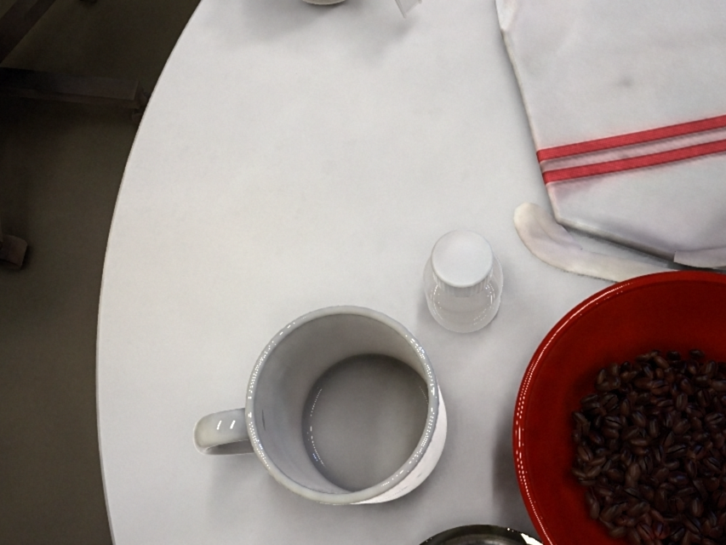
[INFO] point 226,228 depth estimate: 42.5 cm.
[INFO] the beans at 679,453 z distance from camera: 32.9 cm.
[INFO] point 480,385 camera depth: 37.3 cm.
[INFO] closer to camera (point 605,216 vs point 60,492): Point 605,216.
